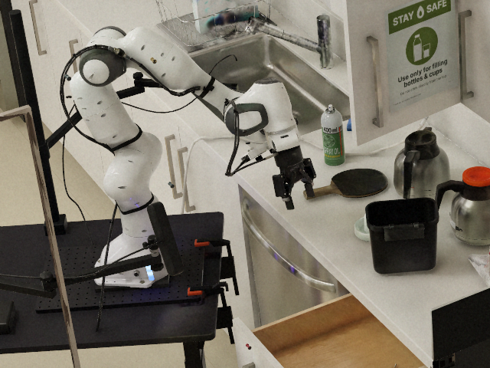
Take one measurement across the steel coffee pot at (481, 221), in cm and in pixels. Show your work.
Real span ≈ 16.9 cm
Edges: (470, 185), (478, 245)
Span in the image = √((478 − 470)² + (245 − 185)²) = 61 px
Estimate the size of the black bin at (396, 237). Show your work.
Real span ≈ 19.5 cm
Edges: (401, 199), (407, 272)
Span in the image = √((407 − 401)² + (272 − 199)²) = 73 px
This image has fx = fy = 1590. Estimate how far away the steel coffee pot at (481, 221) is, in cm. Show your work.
Depth = focal length × real span ÷ span in the image = 1590 × 16.9 ÷ 61 = 440.5 cm
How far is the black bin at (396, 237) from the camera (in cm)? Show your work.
Depth = focal length × real span ÷ span in the image = 1590 × 19.5 ÷ 73 = 424.7 cm
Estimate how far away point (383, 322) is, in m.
4.106
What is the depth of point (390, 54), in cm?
383.2
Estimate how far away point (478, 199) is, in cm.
427.1
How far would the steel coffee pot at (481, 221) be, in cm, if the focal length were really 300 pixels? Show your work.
Depth = focal length × real span ÷ span in the image = 300 × 16.9 ÷ 61 = 83.1 cm
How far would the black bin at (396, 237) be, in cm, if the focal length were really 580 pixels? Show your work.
Depth = focal length × real span ÷ span in the image = 580 × 19.5 ÷ 73 = 154.9 cm
